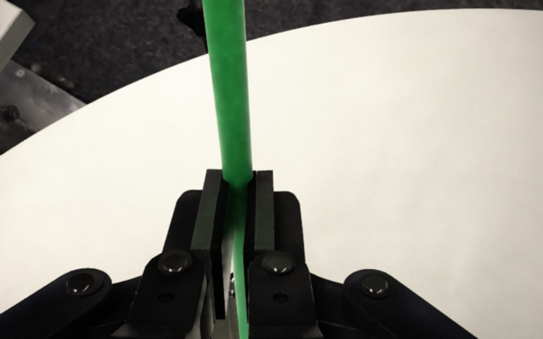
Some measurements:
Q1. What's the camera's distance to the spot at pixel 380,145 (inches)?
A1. 15.8 inches

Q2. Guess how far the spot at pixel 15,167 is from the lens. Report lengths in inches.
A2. 15.8 inches

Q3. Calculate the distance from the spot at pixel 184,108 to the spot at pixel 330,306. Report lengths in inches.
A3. 12.4 inches

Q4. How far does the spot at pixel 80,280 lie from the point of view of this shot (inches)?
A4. 4.2 inches

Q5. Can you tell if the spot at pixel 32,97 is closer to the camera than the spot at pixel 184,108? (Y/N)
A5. N

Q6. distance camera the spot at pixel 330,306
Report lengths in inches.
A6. 4.3 inches

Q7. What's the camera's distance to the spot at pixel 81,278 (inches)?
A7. 4.3 inches

